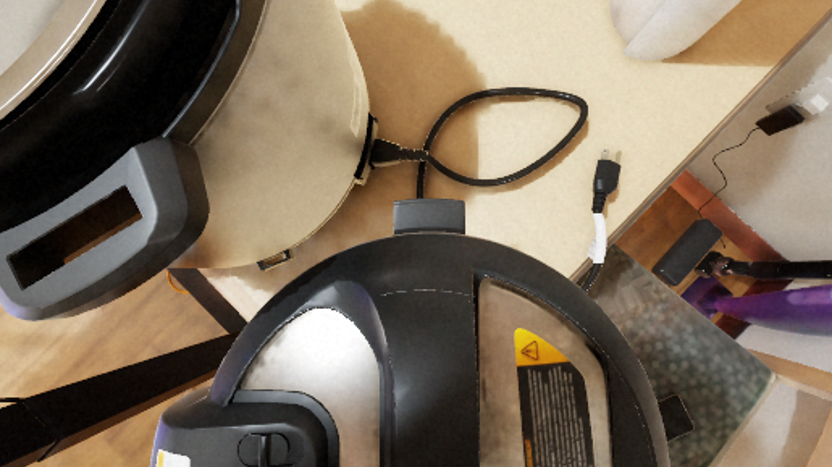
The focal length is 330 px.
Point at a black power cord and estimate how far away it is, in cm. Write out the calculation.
Location: (574, 100)
Opposite edges: (492, 89), (507, 182)
Apparent span = sqrt((507 - 492)^2 + (182 - 89)^2) = 94 px
True span ≈ 9.6 cm
Distance from the camera = focal length * true span / apparent span = 330 * 9.6 / 94 = 33.7 cm
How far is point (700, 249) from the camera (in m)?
1.024
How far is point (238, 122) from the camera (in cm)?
14.3
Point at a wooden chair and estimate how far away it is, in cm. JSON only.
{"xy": [664, 327], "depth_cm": 59.9}
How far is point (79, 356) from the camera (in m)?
1.121
